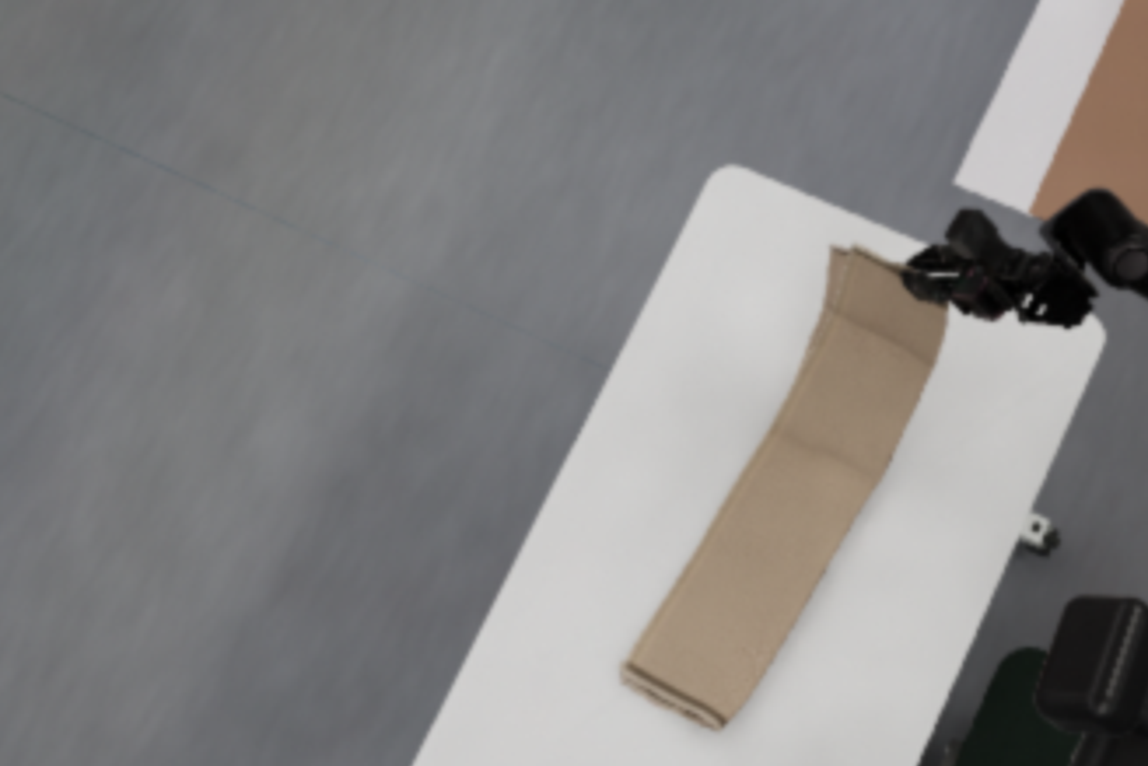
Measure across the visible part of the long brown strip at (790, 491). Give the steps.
True size ≈ 65.9 cm
Edge pixels: (679, 713), (905, 265)
Size in the image = √((905 − 679)² + (713 − 265)²) = 502 px
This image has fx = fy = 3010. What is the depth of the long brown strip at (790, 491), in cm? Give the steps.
Depth = focal length × true size / size in the image = 3010 × 65.9 / 502 = 395.1 cm
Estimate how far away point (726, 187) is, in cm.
420.0
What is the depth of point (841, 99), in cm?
511.1
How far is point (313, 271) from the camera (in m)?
5.02
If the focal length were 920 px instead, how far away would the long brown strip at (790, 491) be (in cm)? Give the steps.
Depth = focal length × true size / size in the image = 920 × 65.9 / 502 = 120.8 cm
